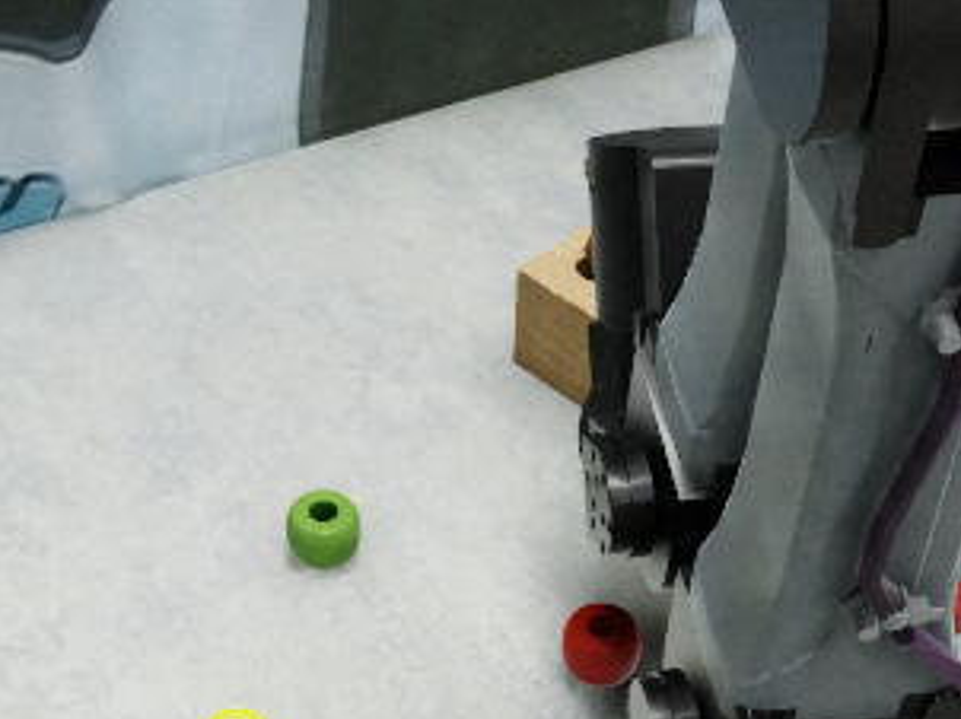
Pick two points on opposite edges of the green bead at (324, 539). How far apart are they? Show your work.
True size ≈ 3.0 cm
Endpoints: (324, 490), (324, 568)
Apparent size = 568 − 490 = 78 px
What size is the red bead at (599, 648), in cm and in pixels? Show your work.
True size ≈ 3.1 cm
Endpoints: (599, 601), (599, 687)
Apparent size = 687 − 601 = 86 px
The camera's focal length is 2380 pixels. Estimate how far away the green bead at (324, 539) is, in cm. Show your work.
Depth = focal length × true size / apparent size = 2380 × 3.0 / 78 = 91.5 cm
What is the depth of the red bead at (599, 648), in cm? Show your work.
Depth = focal length × true size / apparent size = 2380 × 3.1 / 86 = 85.8 cm
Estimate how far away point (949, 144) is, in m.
0.497
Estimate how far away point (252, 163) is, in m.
1.083
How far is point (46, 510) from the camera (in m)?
0.916
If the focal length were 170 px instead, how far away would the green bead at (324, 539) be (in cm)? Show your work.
Depth = focal length × true size / apparent size = 170 × 3.0 / 78 = 6.5 cm
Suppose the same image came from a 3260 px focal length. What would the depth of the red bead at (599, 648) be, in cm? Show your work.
Depth = focal length × true size / apparent size = 3260 × 3.1 / 86 = 117.5 cm
